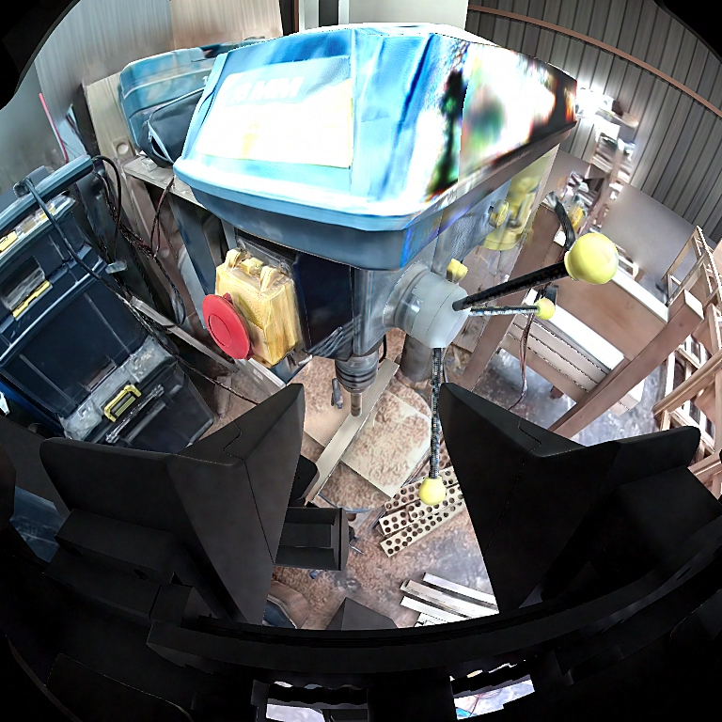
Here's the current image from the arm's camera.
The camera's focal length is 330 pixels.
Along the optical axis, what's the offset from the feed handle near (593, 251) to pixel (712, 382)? Pixel (712, 382) is 64.3 centimeters farther back.
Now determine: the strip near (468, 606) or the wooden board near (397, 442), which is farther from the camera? The strip, it's more distant.
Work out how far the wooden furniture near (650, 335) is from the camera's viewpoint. Somewhere near 41.5 centimeters.
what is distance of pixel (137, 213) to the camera Close to 76.6 centimeters.
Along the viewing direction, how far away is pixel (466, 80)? Approximately 9.5 centimeters.
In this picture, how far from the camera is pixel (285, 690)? Approximately 3.5 centimeters.
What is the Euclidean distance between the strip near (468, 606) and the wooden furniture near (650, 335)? roughly 78.3 centimeters
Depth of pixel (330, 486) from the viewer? It's 49.8 centimeters away.
